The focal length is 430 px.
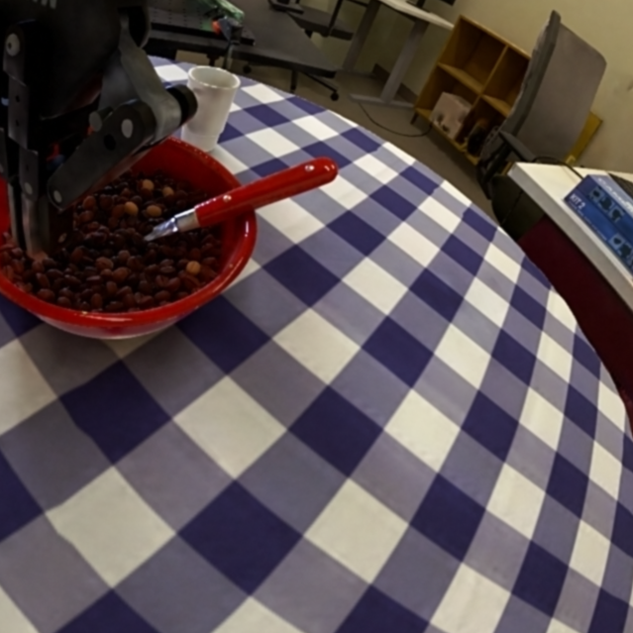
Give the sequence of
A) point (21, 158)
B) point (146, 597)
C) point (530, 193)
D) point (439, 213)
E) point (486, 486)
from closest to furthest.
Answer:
point (21, 158) < point (146, 597) < point (486, 486) < point (439, 213) < point (530, 193)

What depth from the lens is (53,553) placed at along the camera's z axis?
142 mm

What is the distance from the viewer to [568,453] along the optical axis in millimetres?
288

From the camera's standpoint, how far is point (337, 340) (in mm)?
277

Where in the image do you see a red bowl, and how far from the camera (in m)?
[235,233], 0.236 m

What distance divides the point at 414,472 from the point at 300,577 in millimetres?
92

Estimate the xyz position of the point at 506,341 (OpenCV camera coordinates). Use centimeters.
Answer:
(16.3, 2.6, 34.2)

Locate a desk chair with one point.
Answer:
(555, 64)

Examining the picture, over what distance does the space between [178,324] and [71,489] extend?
113 mm

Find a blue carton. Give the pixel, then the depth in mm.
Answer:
(619,205), 583 mm

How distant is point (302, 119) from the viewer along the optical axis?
0.459 meters

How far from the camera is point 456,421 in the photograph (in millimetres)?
271

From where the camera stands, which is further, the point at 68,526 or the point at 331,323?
the point at 331,323

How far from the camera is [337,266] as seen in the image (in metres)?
0.320

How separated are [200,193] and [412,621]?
27.9 centimetres

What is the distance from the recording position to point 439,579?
0.199 meters

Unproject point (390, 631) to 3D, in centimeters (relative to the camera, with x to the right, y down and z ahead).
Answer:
(3.9, 16.0, 17.4)

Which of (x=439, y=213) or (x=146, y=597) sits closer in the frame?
(x=146, y=597)

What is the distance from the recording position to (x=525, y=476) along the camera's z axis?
0.261 m

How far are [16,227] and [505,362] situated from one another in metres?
0.341
